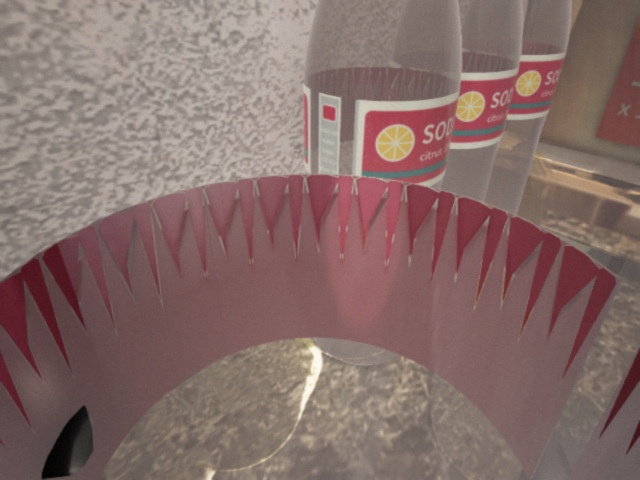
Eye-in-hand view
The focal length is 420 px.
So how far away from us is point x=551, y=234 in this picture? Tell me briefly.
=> Around 0.068 m.
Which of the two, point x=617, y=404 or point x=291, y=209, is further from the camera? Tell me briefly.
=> Point x=291, y=209 lies farther out.
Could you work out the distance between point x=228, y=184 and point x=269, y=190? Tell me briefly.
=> I get 0.009 m.
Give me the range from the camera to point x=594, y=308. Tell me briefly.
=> The depth is 0.061 m.
